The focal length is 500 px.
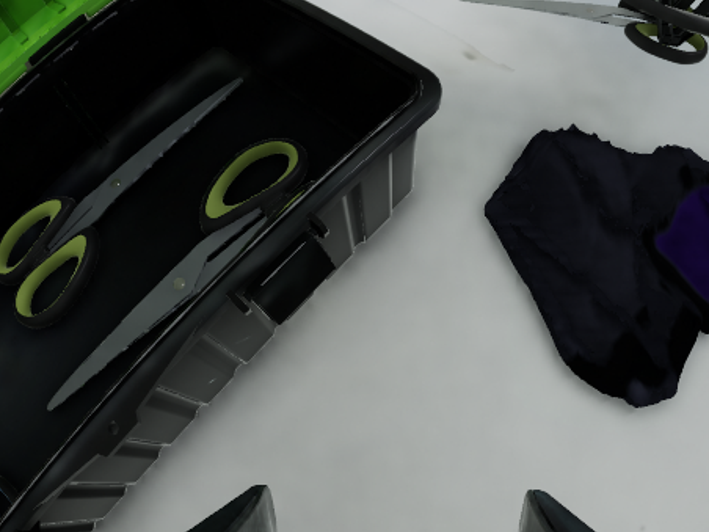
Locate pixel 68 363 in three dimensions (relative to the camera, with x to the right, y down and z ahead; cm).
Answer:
(-16.1, 5.3, 24.7)

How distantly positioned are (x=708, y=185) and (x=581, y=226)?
0.084m

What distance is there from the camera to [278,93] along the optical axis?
304mm

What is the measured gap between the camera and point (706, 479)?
0.197 metres

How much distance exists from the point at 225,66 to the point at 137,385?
0.237 m

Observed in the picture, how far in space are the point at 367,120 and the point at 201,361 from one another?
144 millimetres

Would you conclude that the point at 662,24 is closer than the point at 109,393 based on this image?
No

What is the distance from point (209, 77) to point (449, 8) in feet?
0.583

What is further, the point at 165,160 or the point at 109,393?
the point at 165,160

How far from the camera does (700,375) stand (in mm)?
218

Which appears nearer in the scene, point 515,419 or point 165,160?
point 515,419

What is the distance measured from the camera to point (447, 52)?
0.313m

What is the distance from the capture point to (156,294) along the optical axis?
0.251 m

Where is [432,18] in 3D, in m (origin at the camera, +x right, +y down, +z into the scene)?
(0.052, -0.178, 0.328)

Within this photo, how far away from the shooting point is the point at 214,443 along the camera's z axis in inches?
9.01

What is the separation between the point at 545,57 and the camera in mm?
307

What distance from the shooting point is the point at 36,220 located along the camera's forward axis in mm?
282

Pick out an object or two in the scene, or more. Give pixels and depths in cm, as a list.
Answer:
- green handled scissors [74,233]: 27.0 cm
